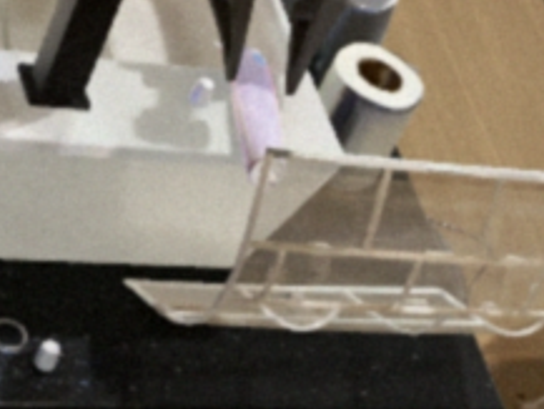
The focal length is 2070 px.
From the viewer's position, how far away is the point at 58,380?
144.0 centimetres

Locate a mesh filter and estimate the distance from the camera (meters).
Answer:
(412,267), 1.421 meters

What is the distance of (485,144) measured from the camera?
3.140 m

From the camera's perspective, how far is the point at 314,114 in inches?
59.87

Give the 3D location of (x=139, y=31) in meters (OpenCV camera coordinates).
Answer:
(-0.108, -0.140, 1.685)

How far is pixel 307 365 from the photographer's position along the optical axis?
1.537m

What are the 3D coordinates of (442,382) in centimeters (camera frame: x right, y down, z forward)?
(13.0, 13.6, 157.6)

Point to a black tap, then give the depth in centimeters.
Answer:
[99,3], 136.8 centimeters

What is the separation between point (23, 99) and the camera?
1.417 meters

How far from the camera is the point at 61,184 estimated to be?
1435 mm

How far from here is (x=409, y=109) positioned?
164.0 centimetres

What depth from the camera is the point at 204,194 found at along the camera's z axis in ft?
4.868
